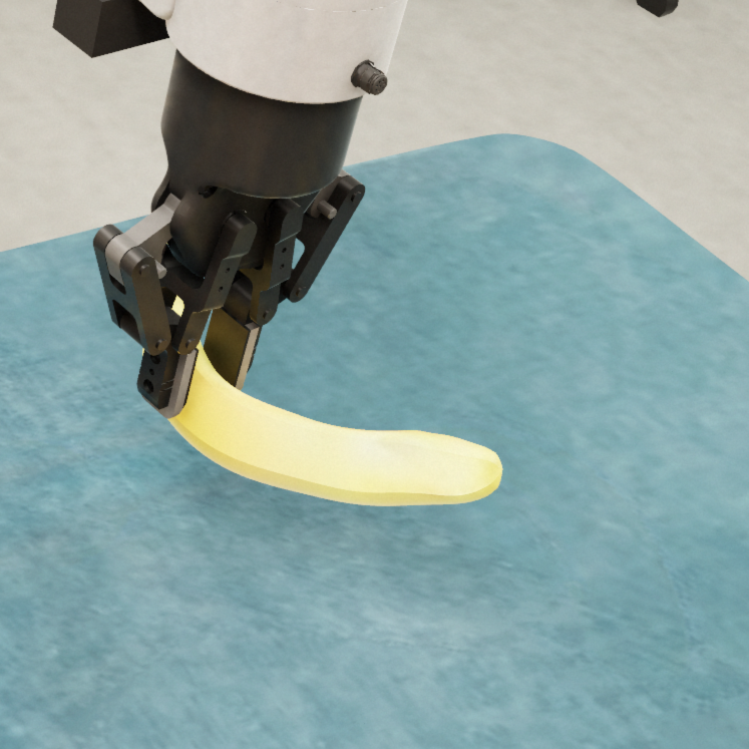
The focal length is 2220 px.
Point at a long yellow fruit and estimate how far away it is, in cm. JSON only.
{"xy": [278, 435], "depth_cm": 93.8}
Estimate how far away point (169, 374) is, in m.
0.933
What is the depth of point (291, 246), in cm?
91.9
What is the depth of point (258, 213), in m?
0.899
